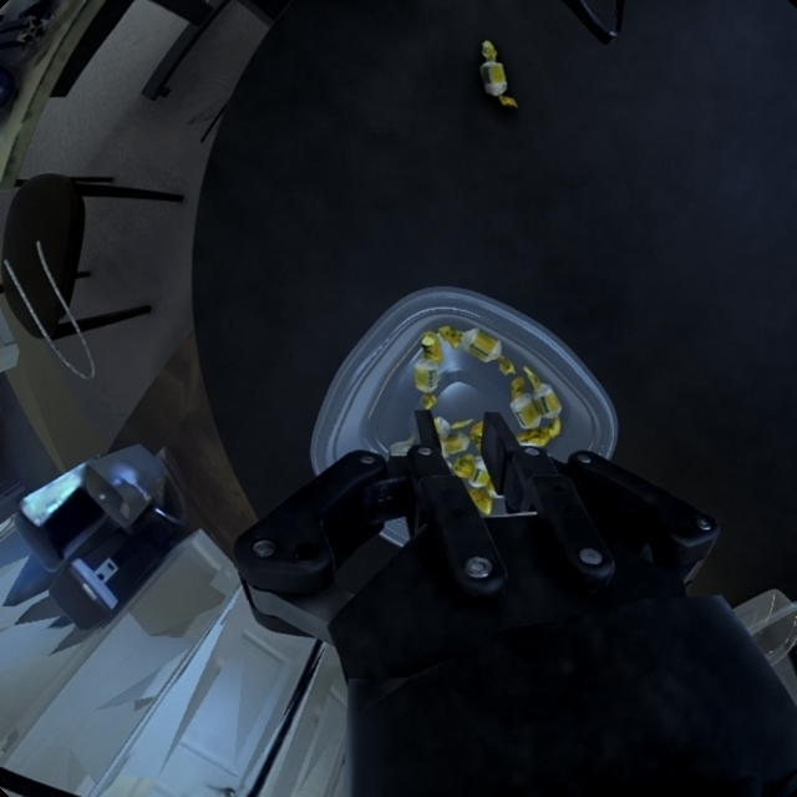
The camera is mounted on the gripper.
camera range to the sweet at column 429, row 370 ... 25.4 cm
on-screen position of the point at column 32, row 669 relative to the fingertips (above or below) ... below
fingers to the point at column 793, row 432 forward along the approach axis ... 3.2 cm
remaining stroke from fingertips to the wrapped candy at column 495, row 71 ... 8.1 cm
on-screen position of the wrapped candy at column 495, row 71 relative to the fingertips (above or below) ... above
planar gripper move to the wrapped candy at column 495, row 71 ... right 3.8 cm, up 20.7 cm
